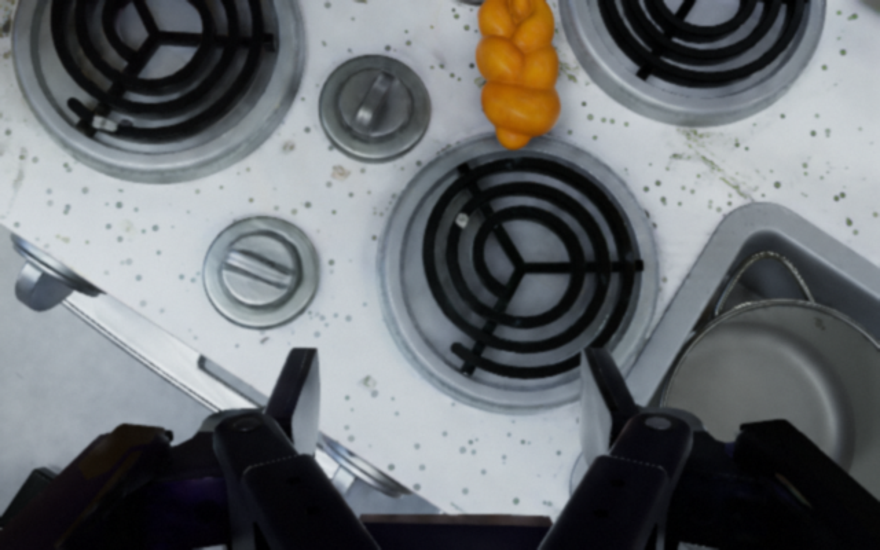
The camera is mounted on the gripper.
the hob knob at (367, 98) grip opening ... 34 mm
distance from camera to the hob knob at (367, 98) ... 392 mm
